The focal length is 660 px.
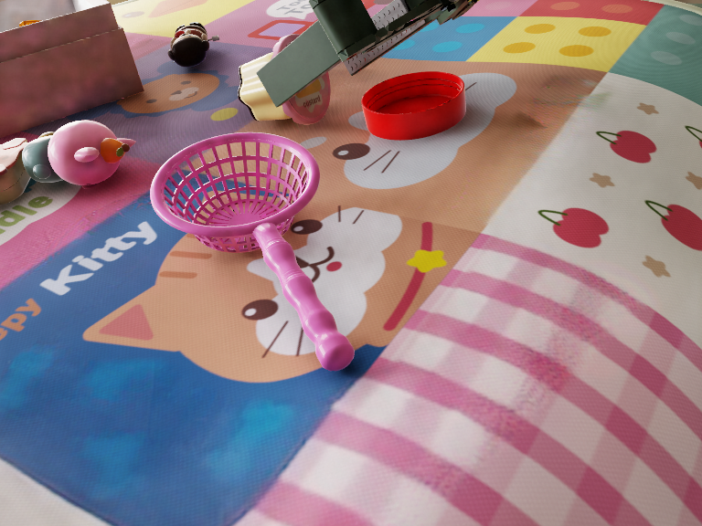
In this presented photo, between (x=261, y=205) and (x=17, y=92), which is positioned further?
(x=17, y=92)

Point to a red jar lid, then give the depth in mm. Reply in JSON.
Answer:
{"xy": [391, 102], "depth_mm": 445}

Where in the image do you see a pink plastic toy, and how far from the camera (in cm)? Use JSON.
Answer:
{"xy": [328, 341], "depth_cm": 24.3}

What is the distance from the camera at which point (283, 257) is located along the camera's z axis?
0.909 ft

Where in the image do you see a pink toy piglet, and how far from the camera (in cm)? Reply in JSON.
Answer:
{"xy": [62, 154], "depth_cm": 38.6}

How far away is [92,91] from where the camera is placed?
1.683 ft

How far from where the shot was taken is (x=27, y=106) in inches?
19.47

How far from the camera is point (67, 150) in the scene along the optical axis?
1.264 ft

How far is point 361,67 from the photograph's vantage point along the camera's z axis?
0.448 m

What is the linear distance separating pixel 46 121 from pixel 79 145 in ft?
0.478

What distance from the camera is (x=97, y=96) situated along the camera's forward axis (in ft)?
1.694

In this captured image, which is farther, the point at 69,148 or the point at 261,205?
the point at 69,148

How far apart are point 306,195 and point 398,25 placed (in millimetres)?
96

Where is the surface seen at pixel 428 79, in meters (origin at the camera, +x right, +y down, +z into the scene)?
(0.051, -0.121, 0.437)

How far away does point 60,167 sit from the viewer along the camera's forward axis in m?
0.389

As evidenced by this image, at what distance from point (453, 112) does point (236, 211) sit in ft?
0.474

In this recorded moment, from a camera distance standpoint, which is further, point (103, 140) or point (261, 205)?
point (103, 140)

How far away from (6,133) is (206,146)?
238 millimetres

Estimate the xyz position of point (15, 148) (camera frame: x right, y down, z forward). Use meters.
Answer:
(-0.213, -0.073, 0.423)

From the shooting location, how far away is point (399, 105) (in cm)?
44.0
